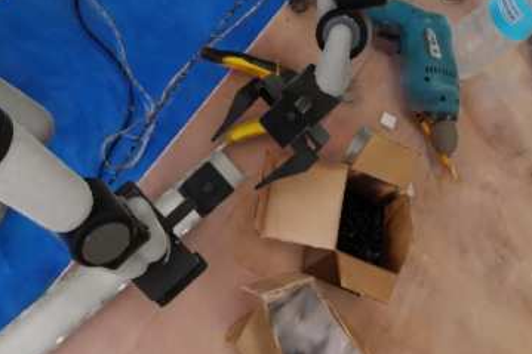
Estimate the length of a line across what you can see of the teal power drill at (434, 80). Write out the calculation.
Real size ≈ 8.2 cm
Edge pixels: (403, 95), (457, 71)
Apparent size = √((457 − 403)² + (95 − 71)²) = 59 px
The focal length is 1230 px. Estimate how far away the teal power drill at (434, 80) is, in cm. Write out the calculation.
Depth = focal length × real size ÷ apparent size = 1230 × 8.2 ÷ 59 = 170.9 cm
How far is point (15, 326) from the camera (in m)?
1.304
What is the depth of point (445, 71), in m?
1.674
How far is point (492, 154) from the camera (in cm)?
176.3
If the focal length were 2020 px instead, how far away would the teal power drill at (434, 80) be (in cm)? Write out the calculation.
Depth = focal length × real size ÷ apparent size = 2020 × 8.2 ÷ 59 = 280.7 cm
